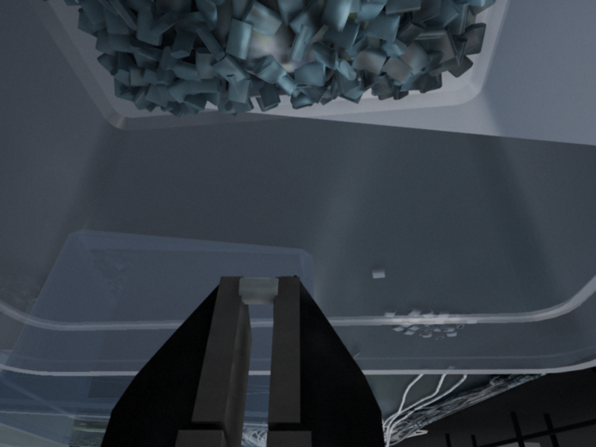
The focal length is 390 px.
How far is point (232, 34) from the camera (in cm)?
13.4
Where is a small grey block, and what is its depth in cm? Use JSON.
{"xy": [248, 285], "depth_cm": 9.6}
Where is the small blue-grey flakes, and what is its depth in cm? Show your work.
Location: (287, 47)
Edges: (247, 7), (333, 69)
Apparent size = √((333 - 247)² + (69 - 7)²) = 106 px
Physical size ≈ 3.5 cm
Distance = focal length × physical size / apparent size = 390 × 3.5 / 106 = 12.9 cm
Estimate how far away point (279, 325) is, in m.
0.089
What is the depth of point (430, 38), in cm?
14.7
